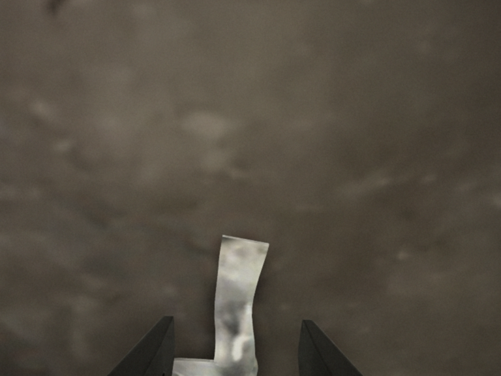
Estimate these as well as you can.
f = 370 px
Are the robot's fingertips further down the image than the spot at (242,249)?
Yes

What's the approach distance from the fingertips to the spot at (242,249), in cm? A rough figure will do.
Around 1 centimetre

